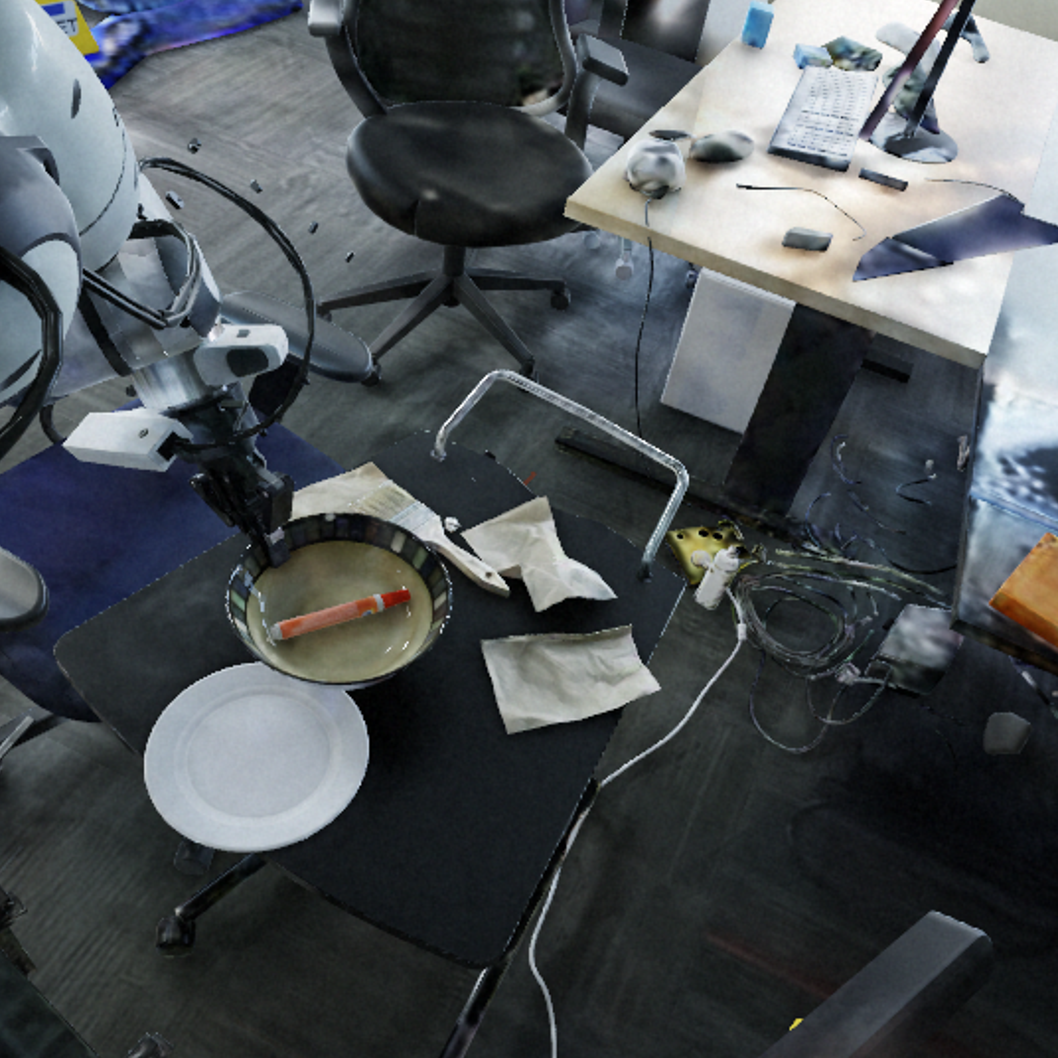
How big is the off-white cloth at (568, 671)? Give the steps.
Real size ≈ 15.6 cm
Edge pixels: (493, 687), (639, 657)
Apparent size = √((639 − 493)² + (687 − 657)²) = 149 px
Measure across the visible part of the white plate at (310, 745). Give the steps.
Real size ≈ 18.8 cm
Edge pixels: (154, 727), (353, 795)
Apparent size = √((353 − 154)² + (795 − 727)²) = 210 px
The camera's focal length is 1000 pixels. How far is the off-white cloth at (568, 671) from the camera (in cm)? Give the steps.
Depth = focal length × real size ÷ apparent size = 1000 × 15.6 ÷ 149 = 104.7 cm
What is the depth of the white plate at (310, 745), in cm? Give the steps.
Depth = focal length × real size ÷ apparent size = 1000 × 18.8 ÷ 210 = 89.5 cm
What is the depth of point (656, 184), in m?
1.638
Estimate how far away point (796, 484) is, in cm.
217.7
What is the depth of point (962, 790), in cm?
187.9
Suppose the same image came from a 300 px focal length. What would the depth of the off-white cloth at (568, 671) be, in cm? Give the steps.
Depth = focal length × real size ÷ apparent size = 300 × 15.6 ÷ 149 = 31.4 cm
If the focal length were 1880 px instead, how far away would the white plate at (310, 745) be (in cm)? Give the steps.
Depth = focal length × real size ÷ apparent size = 1880 × 18.8 ÷ 210 = 168.3 cm
